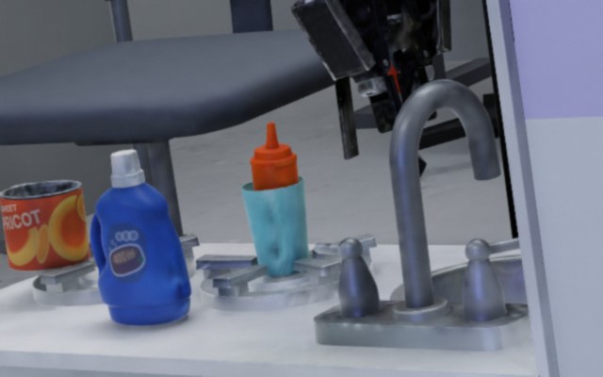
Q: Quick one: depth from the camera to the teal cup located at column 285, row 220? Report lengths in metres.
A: 1.67
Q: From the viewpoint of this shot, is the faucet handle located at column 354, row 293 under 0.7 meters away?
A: No.
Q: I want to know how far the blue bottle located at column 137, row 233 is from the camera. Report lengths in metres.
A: 1.62
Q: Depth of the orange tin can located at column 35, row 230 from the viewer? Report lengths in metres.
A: 1.75
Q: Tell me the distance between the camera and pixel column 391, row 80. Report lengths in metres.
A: 1.52
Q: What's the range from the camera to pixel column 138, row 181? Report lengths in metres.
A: 1.63
